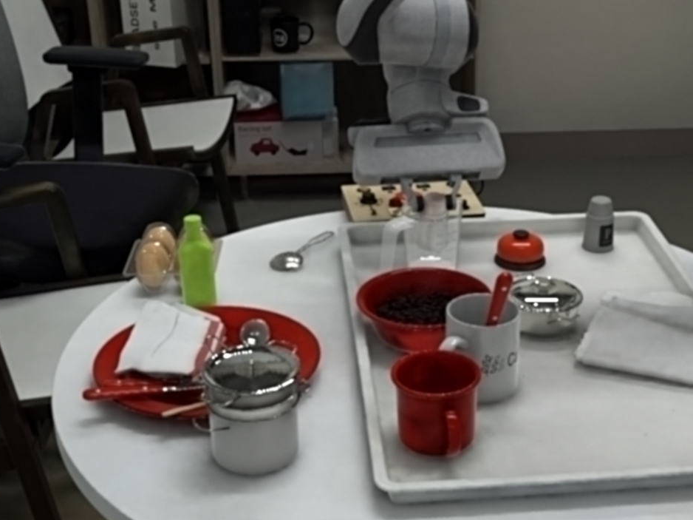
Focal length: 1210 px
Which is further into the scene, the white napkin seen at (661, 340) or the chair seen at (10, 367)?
chair
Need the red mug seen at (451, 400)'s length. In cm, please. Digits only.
11
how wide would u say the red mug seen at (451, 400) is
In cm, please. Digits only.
8
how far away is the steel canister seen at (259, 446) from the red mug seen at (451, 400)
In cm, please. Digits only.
20
